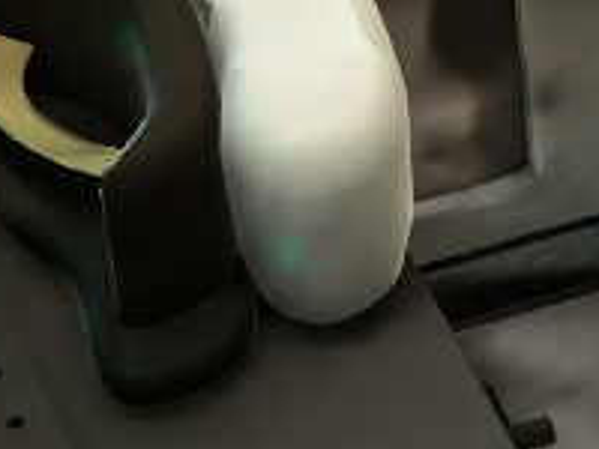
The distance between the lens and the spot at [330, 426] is two hundred eighteen centimetres.
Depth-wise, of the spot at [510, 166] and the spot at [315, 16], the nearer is the spot at [315, 16].
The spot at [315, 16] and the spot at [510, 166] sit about seventy-three centimetres from each other.
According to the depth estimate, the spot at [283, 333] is two hundred twenty-two centimetres from the camera.
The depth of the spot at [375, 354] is two hundred twenty-one centimetres.
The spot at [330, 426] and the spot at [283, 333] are five centimetres apart.
